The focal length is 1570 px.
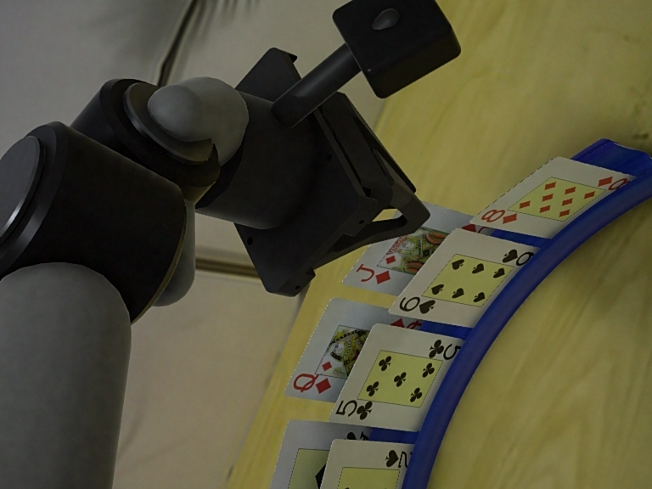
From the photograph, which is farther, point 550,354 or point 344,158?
point 550,354

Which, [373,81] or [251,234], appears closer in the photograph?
[373,81]

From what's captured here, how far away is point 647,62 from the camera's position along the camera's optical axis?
2.873 ft

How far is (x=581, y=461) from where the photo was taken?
2.834 feet

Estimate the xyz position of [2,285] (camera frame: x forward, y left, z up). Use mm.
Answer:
(535, 110, -14)

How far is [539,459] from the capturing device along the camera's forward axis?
883 millimetres

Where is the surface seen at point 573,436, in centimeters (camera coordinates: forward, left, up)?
(87.0, -13.7, -10.7)

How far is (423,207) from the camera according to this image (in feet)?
2.51

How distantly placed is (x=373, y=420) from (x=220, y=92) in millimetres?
314

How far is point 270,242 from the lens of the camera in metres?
0.70

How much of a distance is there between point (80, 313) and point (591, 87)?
455mm

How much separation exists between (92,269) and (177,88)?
3.73 inches

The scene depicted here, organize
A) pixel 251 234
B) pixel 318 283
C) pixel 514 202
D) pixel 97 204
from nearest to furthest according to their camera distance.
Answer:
pixel 97 204 < pixel 251 234 < pixel 514 202 < pixel 318 283

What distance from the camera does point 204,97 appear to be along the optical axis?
0.62 metres

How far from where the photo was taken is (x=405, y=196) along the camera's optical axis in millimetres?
737

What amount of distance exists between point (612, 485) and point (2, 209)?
42.6cm

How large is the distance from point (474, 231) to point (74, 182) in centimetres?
38.0

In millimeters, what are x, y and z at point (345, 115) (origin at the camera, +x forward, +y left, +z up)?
(721, -9, 59)

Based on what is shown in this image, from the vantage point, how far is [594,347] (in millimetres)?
870

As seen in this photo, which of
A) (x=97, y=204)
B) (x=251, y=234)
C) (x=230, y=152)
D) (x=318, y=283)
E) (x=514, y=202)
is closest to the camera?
(x=97, y=204)

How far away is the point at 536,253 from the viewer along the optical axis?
89.1 centimetres

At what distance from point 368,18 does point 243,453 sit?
17.64 inches
